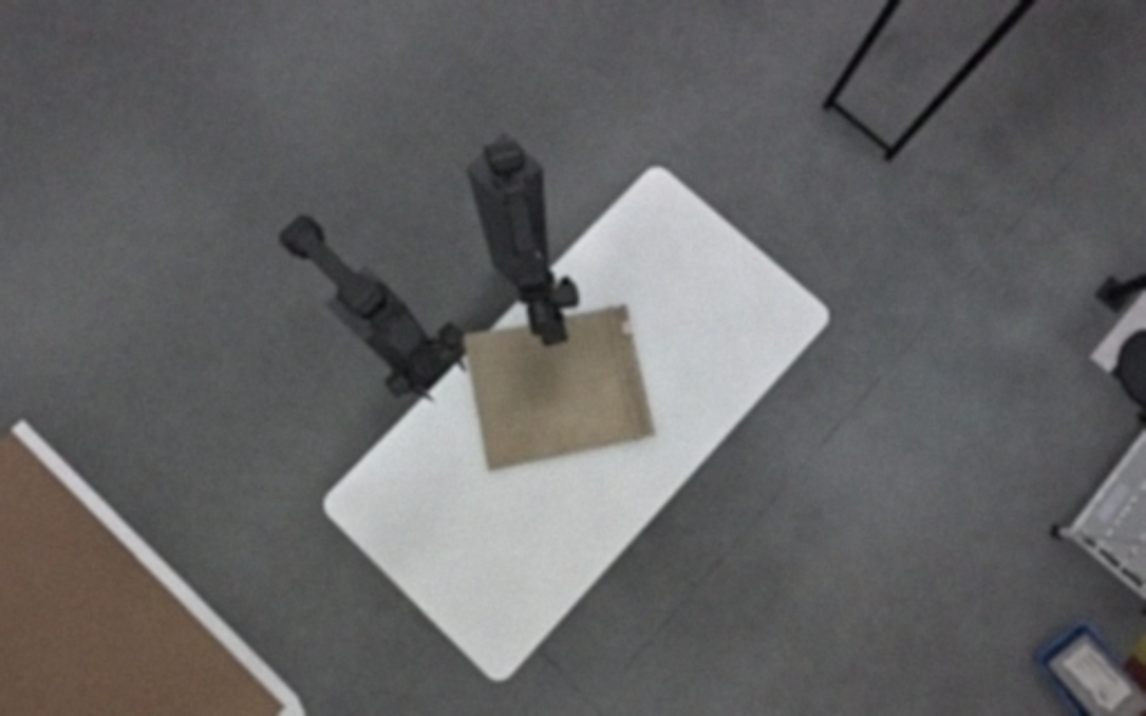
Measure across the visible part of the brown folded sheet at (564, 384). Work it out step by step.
Physical size ≈ 40.2 cm
Edge pixels: (477, 402), (639, 370)
Size in pixels = sqrt((639 - 477)^2 + (402 - 370)^2) = 165 px
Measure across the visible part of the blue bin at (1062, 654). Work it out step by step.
Physical size ≈ 21.4 cm
Edge pixels: (1063, 700), (1117, 660)
Size in pixels = sqrt((1117 - 1063)^2 + (700 - 660)^2) = 67 px
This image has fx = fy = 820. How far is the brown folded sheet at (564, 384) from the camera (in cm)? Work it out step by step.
Distance from the camera = focal length * physical size / size in pixels = 820 * 40.2 / 165 = 199.8 cm
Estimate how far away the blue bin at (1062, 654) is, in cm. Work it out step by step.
Distance from the camera = focal length * physical size / size in pixels = 820 * 21.4 / 67 = 261.9 cm
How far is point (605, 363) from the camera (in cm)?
201.3
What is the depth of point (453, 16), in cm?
309.5
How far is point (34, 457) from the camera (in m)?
2.730
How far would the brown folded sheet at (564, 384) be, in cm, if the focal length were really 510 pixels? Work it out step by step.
Distance from the camera = focal length * physical size / size in pixels = 510 * 40.2 / 165 = 124.3 cm
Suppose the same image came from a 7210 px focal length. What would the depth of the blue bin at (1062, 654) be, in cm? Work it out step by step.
Distance from the camera = focal length * physical size / size in pixels = 7210 * 21.4 / 67 = 2302.9 cm
